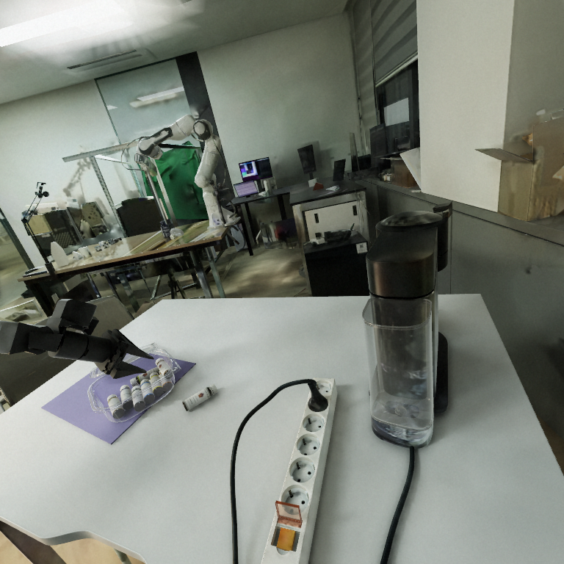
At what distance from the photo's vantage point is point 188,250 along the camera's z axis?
6.553 feet

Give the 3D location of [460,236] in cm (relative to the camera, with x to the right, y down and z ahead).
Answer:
(96.3, -24.3, 158.2)

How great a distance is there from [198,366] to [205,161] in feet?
5.471

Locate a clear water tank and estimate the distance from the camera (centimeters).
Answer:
[393, 370], 42.5 centimeters

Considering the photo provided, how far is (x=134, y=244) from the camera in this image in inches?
92.89

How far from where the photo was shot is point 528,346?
122.7 cm

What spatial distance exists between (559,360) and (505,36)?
118.2cm

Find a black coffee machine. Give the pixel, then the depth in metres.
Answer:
(407, 275), 0.434 metres

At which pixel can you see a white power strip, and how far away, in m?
[299, 513], 0.372 m

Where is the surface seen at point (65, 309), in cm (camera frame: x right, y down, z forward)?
(-45.0, 5.7, 61.1)

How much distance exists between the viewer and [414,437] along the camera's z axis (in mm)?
463

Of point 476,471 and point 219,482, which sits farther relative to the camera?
point 219,482

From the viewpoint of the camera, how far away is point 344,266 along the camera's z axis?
224.9 cm

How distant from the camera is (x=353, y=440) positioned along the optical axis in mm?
510

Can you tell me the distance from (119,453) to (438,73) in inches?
79.03

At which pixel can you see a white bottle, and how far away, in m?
(191, 402), 0.653 m

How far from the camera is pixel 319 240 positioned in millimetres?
2288

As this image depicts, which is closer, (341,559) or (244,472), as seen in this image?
(341,559)

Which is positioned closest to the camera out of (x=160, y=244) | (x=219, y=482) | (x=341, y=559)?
(x=341, y=559)

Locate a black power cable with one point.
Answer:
[261, 403]

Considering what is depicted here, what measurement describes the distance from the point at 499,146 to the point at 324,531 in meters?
1.430

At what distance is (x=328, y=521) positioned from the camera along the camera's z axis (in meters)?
0.409
